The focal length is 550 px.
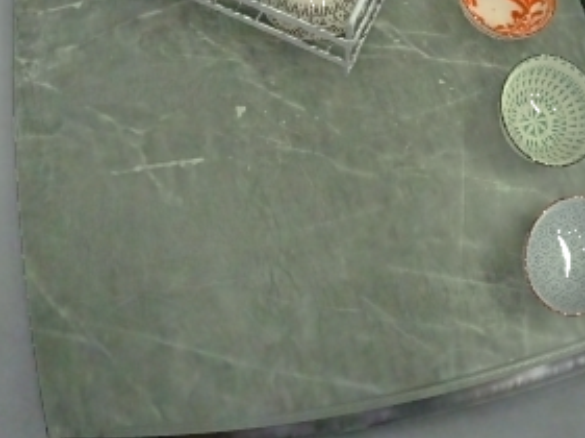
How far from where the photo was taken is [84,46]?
1.946 feet

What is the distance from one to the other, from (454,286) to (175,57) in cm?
39.3

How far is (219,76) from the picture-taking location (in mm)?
583

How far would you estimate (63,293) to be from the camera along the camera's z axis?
22.35 inches

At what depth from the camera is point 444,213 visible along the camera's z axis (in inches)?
22.05

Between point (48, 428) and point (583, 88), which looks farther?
point (48, 428)

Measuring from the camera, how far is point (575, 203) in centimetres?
50.9

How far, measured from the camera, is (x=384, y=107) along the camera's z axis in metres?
0.57

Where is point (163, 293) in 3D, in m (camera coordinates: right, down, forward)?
(-0.133, 0.080, 0.564)

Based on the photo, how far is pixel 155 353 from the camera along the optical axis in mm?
559

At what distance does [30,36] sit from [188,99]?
0.23 m

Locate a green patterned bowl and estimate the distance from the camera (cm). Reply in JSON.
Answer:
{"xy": [556, 96], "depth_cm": 54.4}

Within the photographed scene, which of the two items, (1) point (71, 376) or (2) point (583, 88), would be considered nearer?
(2) point (583, 88)

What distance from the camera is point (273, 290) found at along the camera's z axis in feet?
1.84

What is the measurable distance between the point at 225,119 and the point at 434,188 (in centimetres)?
23.3

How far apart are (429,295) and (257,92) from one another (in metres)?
0.28

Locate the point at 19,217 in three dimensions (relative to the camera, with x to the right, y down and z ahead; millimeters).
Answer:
(-318, 8, 590)

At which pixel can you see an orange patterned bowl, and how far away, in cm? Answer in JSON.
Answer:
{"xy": [511, 3], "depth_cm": 56.3}
